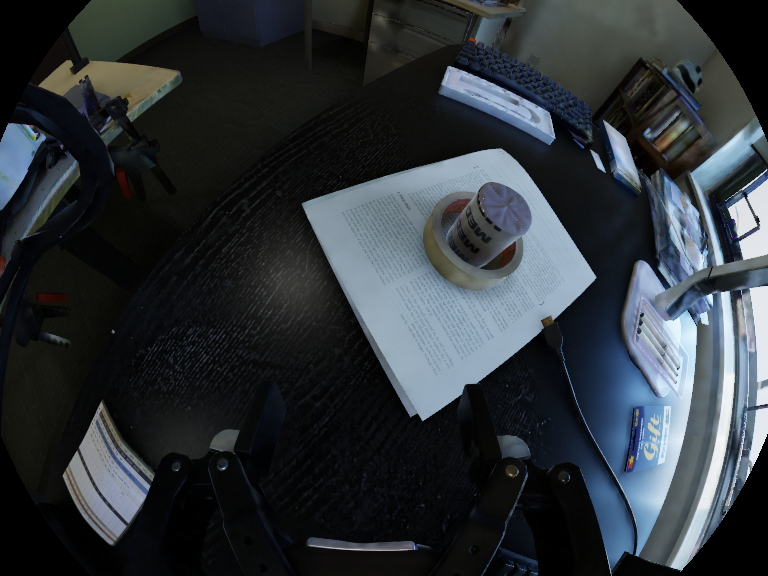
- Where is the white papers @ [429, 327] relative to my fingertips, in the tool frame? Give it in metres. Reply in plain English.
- It's 0.045 m to the right, 0.046 m down and 0.102 m forward in the gripper's frame.
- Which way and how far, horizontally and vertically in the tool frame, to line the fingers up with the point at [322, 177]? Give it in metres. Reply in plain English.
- In the gripper's frame, pointing the fingers straight at the point at [322, 177] calls for a shift of 0.058 m to the left and 0.064 m up.
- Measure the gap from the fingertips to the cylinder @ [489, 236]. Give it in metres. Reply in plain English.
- Estimated at 0.146 m.
